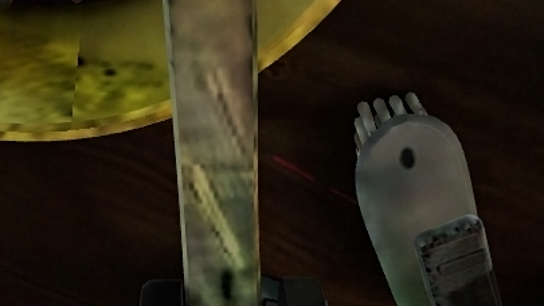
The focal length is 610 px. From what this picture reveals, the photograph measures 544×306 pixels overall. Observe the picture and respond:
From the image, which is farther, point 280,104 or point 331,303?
point 331,303

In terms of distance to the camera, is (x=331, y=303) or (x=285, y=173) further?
(x=331, y=303)

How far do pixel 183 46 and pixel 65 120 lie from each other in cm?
7.5

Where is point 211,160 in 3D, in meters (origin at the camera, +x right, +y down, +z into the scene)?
(-0.009, 0.001, 0.086)

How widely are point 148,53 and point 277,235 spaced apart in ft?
0.37

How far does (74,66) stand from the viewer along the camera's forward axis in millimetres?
151

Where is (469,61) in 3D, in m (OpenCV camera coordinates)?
(0.067, -0.031, 0.214)

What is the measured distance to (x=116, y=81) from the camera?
147mm

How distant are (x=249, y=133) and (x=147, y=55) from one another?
7.5 centimetres

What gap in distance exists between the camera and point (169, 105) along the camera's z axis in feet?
0.45

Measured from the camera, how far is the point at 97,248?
0.774ft

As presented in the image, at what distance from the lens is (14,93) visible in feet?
0.47

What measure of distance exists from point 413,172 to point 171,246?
9.8cm

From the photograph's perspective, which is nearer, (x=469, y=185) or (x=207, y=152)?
(x=207, y=152)

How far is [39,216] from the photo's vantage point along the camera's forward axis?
225mm

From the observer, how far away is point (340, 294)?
0.26m

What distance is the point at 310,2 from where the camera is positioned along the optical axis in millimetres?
133

